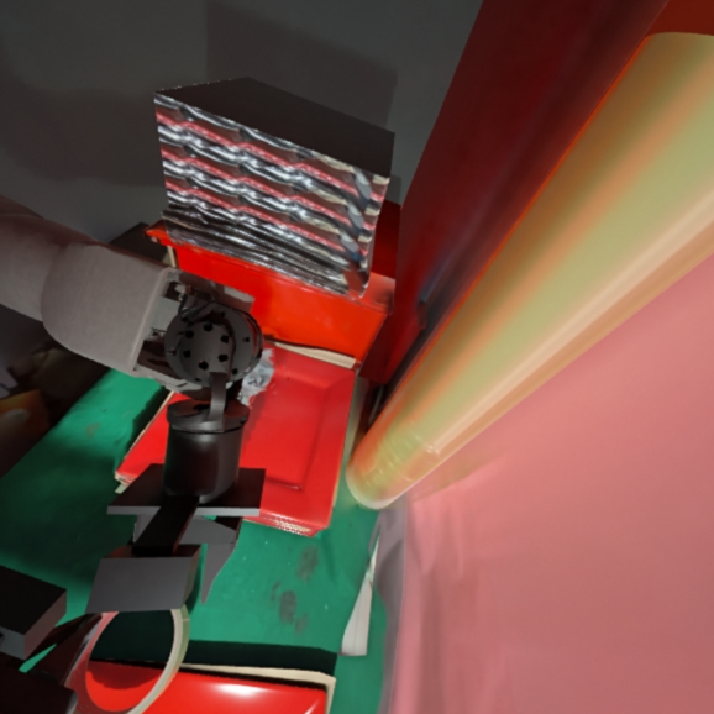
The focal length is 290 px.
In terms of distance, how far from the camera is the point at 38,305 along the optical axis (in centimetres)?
24.6

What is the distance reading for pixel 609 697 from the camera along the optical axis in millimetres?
183

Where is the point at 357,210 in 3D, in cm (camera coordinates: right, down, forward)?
(-0.1, -15.9, 30.9)

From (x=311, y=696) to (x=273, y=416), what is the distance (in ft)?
1.011

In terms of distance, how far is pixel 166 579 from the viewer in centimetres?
14.9

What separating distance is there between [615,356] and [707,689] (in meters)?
0.193

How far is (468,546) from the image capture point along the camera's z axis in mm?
349

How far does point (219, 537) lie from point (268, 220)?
0.316 metres

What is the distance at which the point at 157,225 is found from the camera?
1.339 ft

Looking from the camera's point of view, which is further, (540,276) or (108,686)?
(108,686)

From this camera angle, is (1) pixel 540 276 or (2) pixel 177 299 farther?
(2) pixel 177 299

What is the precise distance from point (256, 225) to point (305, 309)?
6.85 inches

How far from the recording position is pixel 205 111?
0.863 ft

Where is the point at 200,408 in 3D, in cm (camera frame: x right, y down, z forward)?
(-13.4, 4.3, 24.4)

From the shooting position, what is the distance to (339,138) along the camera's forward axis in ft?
1.086

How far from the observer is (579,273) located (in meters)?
0.159

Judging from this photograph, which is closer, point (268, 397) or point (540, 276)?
point (540, 276)
